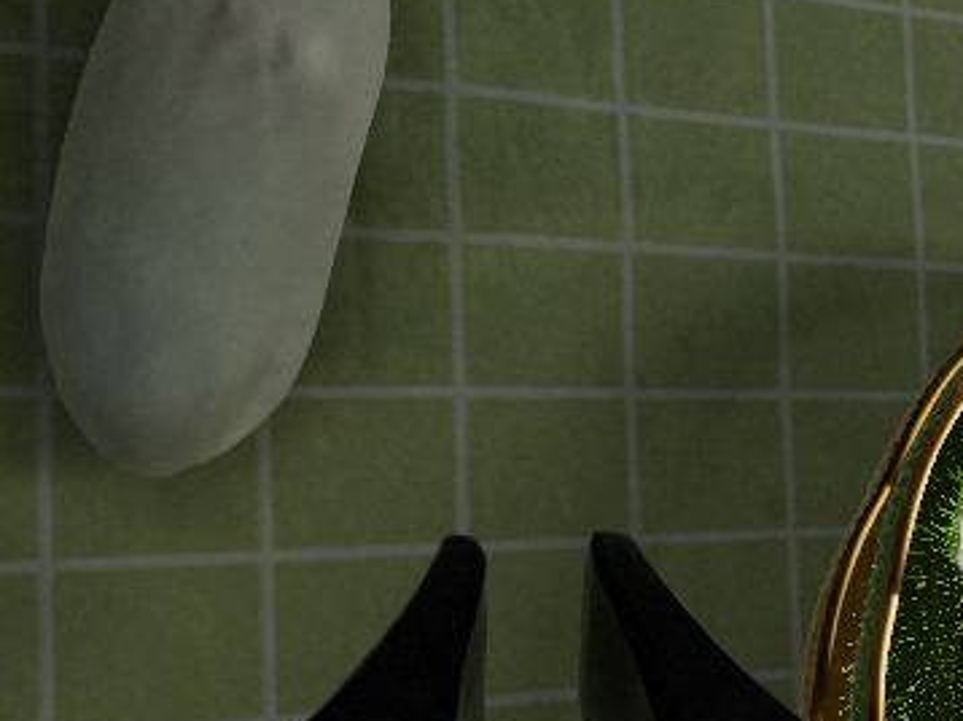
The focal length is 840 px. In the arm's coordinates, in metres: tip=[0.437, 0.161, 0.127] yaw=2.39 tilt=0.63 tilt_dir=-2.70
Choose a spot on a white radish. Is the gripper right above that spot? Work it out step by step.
White radish: at (246, 47)
Going straight down, the gripper lands at: (439, 553)
Error right in the picture ≈ -0.046 m
Error up in the picture ≈ 0.096 m
Picture right, in the arm's axes = (cos(yaw), sin(yaw)) = (cos(2.39), sin(2.39)) = (-0.731, 0.683)
Picture up, in the arm's axes = (-sin(yaw), cos(yaw)) = (-0.683, -0.731)
Move = error right × picture right + error up × picture up = -0.046 × (-0.731, 0.683) + 0.096 × (-0.683, -0.731) = (-0.032, -0.102) m
Goal = tip + move = (0.437, 0.161) + (-0.032, -0.102) = (0.405, 0.059) m
Distance to move = √((-0.032)² + (-0.102)²) = 0.107 m
Lined up (within 0.02 m)? 0.107 ≥ 0.02, so no
